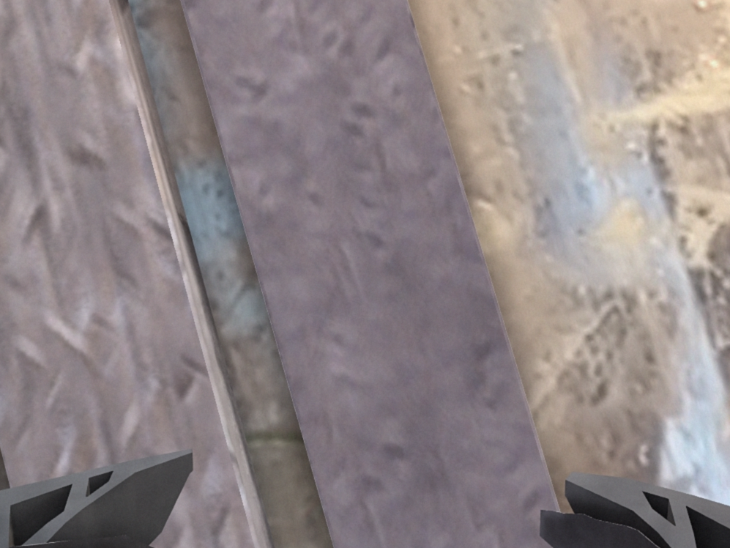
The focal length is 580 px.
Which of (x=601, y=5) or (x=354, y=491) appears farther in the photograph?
(x=601, y=5)

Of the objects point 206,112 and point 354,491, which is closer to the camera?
point 354,491

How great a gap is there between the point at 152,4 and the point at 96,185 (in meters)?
0.072

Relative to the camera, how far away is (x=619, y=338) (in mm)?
198

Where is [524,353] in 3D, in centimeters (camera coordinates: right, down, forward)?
(5.5, 2.7, 19.8)

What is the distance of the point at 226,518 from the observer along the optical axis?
0.176 meters

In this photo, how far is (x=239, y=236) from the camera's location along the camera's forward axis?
0.656 ft

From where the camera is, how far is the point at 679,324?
198 millimetres

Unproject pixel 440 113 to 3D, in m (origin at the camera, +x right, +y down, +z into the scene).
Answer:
(0.024, -0.050, 0.182)

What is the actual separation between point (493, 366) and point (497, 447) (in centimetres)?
2.5

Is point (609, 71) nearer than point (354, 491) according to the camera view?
No

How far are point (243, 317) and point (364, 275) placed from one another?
0.158 feet

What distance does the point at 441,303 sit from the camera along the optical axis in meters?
0.179

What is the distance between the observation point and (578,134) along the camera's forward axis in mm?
201

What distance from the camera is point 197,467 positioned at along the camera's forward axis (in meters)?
0.177

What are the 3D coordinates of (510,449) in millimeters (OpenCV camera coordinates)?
(45, 54, 177)

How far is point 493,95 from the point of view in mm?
202

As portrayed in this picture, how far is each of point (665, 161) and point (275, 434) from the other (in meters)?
0.164

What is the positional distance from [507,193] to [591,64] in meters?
0.054

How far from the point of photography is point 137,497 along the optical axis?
10.4 cm

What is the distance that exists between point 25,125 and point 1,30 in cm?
3.2
